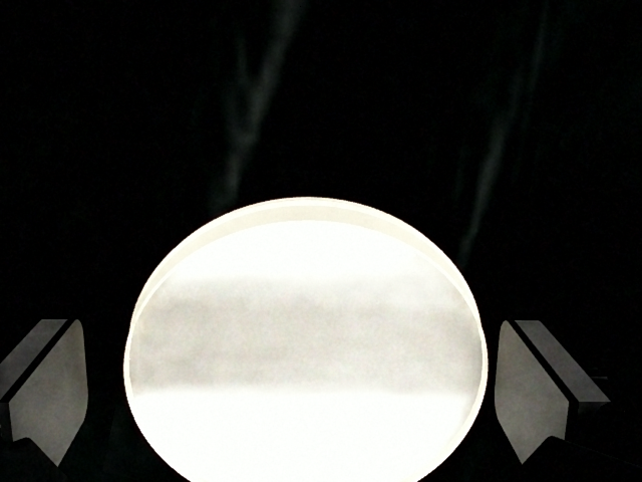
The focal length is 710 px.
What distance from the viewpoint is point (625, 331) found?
16.4 cm

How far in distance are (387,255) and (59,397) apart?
0.067 metres

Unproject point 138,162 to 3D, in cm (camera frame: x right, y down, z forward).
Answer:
(-3.6, -1.6, 14.2)

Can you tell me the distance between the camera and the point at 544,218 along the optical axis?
0.150m

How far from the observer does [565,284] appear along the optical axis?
0.517 ft

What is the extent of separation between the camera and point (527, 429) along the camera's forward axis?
129mm

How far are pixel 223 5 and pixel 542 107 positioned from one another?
6.4 cm

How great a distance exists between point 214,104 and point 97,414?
0.271 feet

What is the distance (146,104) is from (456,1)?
0.061 metres

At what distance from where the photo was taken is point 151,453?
17.6 cm

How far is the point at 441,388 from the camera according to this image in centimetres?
15.5

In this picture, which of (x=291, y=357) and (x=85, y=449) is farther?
(x=85, y=449)

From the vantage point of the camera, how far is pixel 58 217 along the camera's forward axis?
0.147 meters

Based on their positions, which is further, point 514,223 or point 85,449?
point 85,449

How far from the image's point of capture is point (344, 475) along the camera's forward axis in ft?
0.547

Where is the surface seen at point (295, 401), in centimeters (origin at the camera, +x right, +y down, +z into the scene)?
(-0.6, 3.5, 15.6)

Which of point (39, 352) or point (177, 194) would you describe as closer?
point (39, 352)

